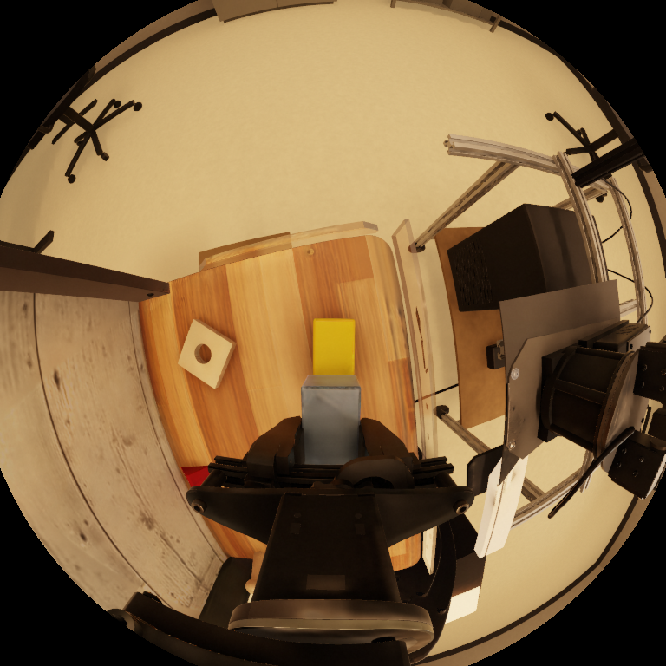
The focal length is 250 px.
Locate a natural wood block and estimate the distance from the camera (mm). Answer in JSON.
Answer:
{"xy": [192, 355], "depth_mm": 186}

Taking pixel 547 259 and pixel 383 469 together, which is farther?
pixel 547 259

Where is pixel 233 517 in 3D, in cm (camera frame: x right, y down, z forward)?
(-3.4, 6.3, 6.4)

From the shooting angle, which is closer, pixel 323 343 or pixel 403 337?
pixel 323 343

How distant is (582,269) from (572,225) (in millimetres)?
80

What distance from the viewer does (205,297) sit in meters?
0.194

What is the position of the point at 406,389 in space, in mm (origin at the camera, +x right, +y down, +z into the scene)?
(62, 48, 198)

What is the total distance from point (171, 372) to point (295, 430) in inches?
6.38

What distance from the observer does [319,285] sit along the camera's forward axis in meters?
0.195

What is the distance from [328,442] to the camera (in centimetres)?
11.7

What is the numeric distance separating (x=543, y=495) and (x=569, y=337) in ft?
0.932

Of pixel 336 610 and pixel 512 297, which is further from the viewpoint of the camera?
pixel 512 297

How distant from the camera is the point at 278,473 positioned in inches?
3.23

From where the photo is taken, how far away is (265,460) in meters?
0.079

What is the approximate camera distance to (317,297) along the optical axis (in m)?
0.195

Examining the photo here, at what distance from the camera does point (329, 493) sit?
0.209ft

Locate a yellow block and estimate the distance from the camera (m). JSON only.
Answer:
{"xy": [327, 359], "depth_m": 0.168}

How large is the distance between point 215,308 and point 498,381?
0.691m

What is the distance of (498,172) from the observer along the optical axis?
0.247m
